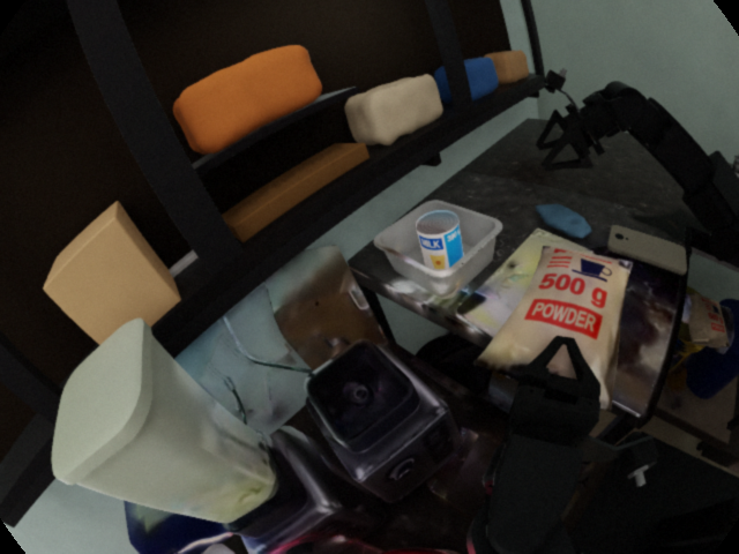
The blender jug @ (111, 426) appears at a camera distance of 13 centimeters.
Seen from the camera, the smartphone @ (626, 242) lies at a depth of 40 centimeters.
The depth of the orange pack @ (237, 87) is 29 centimeters.
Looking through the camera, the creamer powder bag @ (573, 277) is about 28 centimeters away.
